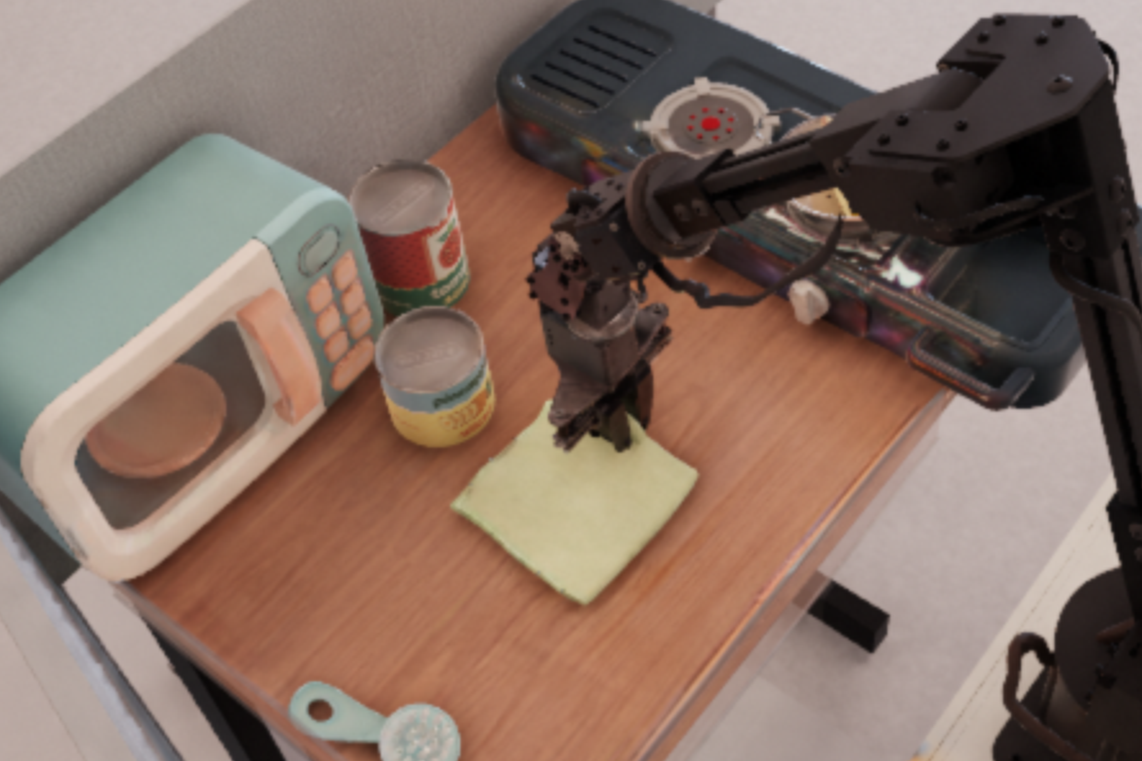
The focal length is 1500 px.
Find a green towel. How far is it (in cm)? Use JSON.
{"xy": [551, 520], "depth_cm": 85.8}
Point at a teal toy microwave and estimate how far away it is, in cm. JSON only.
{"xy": [230, 289], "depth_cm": 80.3}
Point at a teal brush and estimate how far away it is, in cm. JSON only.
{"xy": [417, 734], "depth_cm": 77.1}
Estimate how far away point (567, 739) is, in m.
0.781
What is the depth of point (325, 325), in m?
0.881
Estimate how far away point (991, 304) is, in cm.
93.2
